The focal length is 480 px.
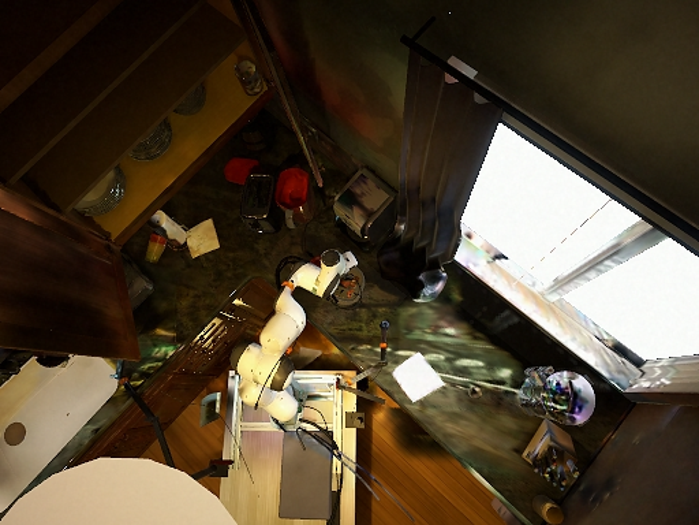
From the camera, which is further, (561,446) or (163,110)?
(561,446)

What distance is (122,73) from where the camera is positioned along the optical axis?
4.486 ft

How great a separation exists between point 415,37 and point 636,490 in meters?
1.52

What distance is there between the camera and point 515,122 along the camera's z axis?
3.349 feet

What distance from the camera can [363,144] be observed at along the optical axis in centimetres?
184.8

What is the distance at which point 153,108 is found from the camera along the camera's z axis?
159.9 centimetres

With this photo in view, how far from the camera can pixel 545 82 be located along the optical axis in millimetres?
894

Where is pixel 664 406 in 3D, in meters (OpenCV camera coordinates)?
(1.149, 0.526, 1.742)

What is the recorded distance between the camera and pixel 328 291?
1.76m

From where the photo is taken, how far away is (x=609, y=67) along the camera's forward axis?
2.518 ft

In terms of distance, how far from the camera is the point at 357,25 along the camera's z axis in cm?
121.1

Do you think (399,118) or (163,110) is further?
(163,110)

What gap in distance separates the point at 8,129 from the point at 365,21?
3.429 ft

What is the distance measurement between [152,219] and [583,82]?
5.859ft

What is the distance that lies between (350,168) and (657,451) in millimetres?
1598

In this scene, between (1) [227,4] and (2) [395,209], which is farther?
(2) [395,209]

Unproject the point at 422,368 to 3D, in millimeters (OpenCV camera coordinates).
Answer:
(318, 461, 2079)

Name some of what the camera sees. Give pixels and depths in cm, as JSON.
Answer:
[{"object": "white paper", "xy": [417, 375], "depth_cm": 207.4}, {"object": "cupboard door", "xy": [253, 14], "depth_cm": 109.8}]
